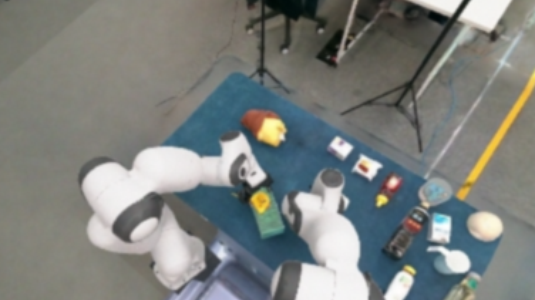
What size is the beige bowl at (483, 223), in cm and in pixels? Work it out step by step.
Real size ≈ 10.7 cm
Edges: (474, 235), (495, 215)
Size in pixels = sqrt((495 - 474)^2 + (235 - 215)^2) = 29 px
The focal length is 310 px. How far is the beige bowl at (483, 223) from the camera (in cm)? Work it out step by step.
Depth = focal length * real size / size in pixels = 310 * 10.7 / 29 = 114.4 cm
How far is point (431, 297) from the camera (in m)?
1.16
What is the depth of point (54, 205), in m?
2.21
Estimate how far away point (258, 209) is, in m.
1.20
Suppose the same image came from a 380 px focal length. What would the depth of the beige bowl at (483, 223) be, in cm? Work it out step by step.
Depth = focal length * real size / size in pixels = 380 * 10.7 / 29 = 140.2 cm
